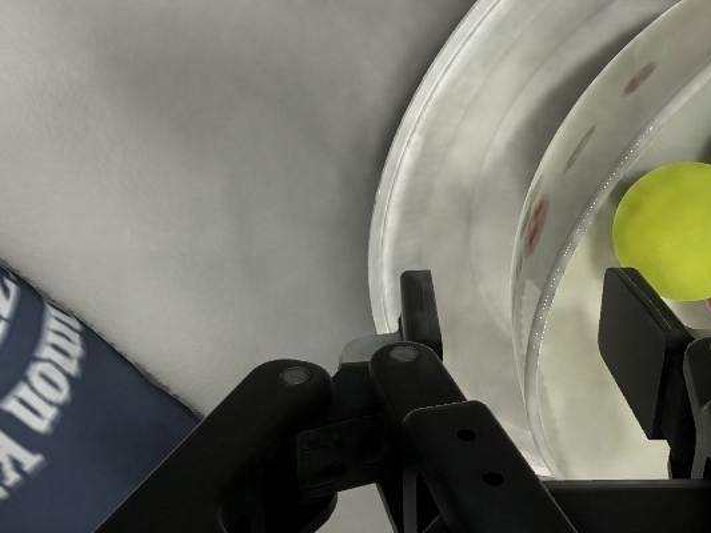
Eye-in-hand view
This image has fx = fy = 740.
Checking: how far is the yellow ball at (696, 207) from my camera right now? [cm] Just the number.
Answer:
19.1
Is it the spot at (650, 444) or the spot at (586, 524) that's farther from the camera?
Answer:
spot at (650, 444)
Looking at this photo, what's the depth of the spot at (678, 88)? [cm] Just the number.
Answer:
13.5
How much greater is the camera distance to the spot at (500, 79) than to the spot at (682, 359)? [cm] Just the number.
Answer:
6.3
